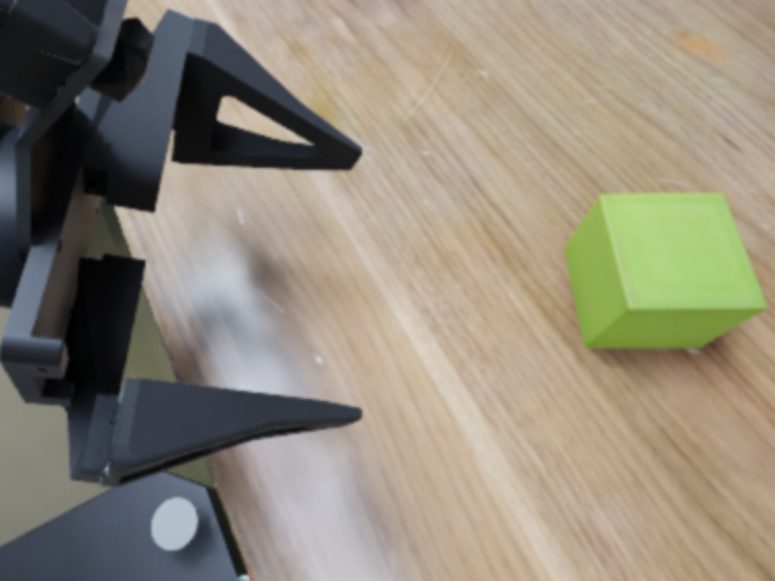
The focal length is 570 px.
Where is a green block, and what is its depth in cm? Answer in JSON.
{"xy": [645, 252], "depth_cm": 23.8}
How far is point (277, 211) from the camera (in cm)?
31.8
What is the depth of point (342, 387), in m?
0.269
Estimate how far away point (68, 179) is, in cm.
15.5
